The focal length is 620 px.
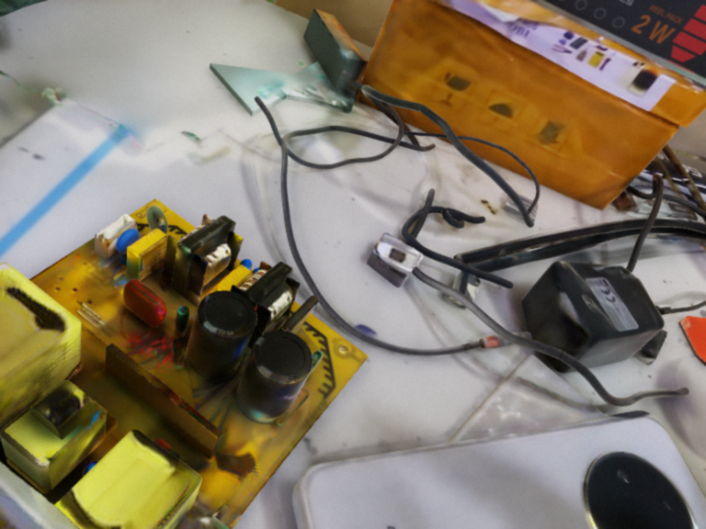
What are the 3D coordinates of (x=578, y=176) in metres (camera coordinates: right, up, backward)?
(0.140, 0.055, -0.388)

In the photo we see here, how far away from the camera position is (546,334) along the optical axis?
30.2 cm

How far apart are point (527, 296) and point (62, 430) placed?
0.735 feet

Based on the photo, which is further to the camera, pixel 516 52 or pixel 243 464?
pixel 516 52

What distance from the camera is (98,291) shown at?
0.818 feet

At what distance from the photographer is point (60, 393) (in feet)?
0.625

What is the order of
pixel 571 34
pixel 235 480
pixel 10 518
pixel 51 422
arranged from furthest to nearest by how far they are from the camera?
pixel 571 34 > pixel 235 480 > pixel 51 422 > pixel 10 518

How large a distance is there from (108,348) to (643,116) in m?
0.302

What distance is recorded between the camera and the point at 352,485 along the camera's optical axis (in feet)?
0.720

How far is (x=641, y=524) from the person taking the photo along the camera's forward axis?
9.56 inches

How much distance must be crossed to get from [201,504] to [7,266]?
0.103 meters

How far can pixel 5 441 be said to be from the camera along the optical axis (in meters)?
0.186

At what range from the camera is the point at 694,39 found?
1.035 ft

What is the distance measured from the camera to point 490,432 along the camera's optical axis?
0.864 ft

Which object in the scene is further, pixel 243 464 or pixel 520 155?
pixel 520 155

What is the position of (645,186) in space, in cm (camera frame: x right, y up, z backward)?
(19.8, 5.2, -42.1)

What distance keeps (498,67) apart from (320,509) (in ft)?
0.851

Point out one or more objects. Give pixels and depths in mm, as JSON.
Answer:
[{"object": "pale teal board", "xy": [313, 81], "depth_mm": 389}, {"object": "dark block", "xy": [323, 35], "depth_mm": 399}, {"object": "dark grey cable", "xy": [499, 342], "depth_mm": 294}, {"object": "black strip", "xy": [575, 246], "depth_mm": 360}, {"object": "black power adapter", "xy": [591, 295], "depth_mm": 296}, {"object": "orange-brown package", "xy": [566, 36], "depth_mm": 329}]
